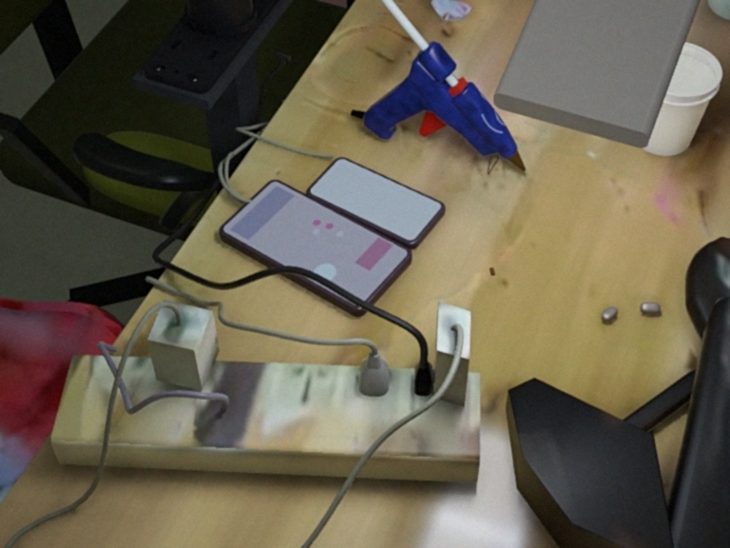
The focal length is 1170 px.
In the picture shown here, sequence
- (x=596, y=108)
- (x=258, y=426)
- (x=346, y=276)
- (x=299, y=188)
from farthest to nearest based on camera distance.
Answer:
(x=299, y=188) → (x=346, y=276) → (x=258, y=426) → (x=596, y=108)

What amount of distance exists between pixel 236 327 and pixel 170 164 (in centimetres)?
41.7

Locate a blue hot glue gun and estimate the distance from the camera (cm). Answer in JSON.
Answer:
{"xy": [428, 82], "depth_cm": 100.0}

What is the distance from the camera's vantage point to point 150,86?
3.618ft

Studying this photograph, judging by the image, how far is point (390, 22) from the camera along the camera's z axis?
3.865ft

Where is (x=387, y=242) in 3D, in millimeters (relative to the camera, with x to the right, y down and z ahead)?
(19, -26, 973)

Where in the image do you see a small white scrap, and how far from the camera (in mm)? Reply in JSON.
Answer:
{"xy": [445, 10], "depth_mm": 1177}

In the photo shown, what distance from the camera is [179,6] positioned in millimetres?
1666

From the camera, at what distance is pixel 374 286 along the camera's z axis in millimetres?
943

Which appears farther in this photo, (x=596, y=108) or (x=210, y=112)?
(x=210, y=112)

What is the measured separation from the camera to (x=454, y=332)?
2.660 ft

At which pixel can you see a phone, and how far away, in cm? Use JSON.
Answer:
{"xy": [381, 197], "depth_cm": 100.9}

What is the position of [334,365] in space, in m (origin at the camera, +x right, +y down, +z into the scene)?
(-0.023, 0.068, 0.866)

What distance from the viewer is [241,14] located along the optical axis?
1.12 meters

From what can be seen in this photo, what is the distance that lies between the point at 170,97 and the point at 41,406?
36.0 centimetres

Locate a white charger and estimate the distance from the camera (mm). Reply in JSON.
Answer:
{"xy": [200, 351], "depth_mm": 827}

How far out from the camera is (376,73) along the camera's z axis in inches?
44.41

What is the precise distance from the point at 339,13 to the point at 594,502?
40.59 inches

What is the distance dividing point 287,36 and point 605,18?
106.4 centimetres

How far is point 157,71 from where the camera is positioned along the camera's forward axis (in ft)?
3.60

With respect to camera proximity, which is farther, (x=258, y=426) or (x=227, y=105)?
(x=227, y=105)
